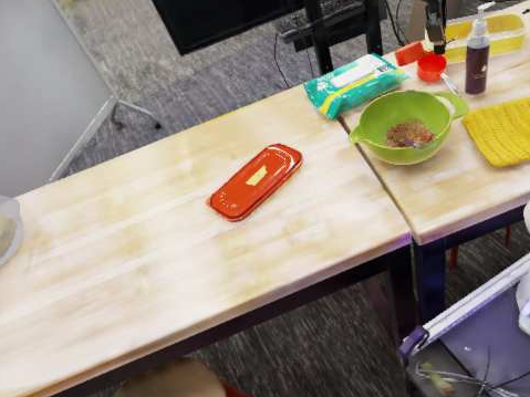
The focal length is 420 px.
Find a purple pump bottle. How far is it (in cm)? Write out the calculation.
Location: (481, 51)
Endpoints: (473, 97), (483, 4)
Span in the image = √((483 - 473)² + (97 - 4)²) = 94 px
True span ≈ 21.1 cm
Distance = focal length × true span / span in the image = 420 × 21.1 / 94 = 94.3 cm
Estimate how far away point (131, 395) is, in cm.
103.2
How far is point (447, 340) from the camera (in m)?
0.81
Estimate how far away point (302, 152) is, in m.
1.01
